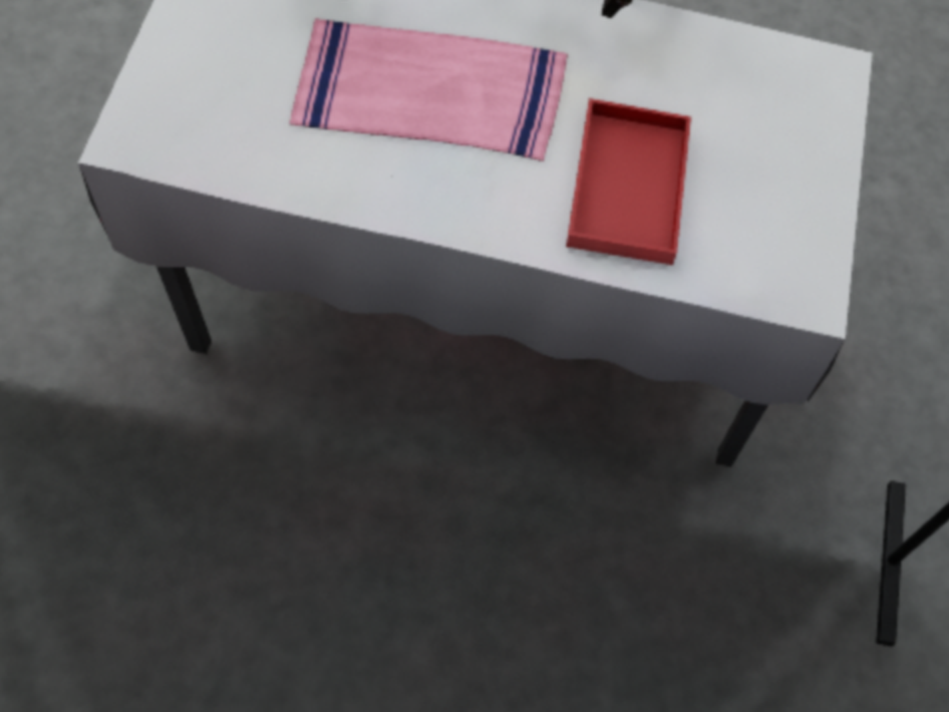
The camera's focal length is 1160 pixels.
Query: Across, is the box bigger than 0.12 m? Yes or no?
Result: yes
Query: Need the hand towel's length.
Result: 0.48 m
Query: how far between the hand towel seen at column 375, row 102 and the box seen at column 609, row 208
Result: 0.48 m
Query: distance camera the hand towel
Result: 2.14 m
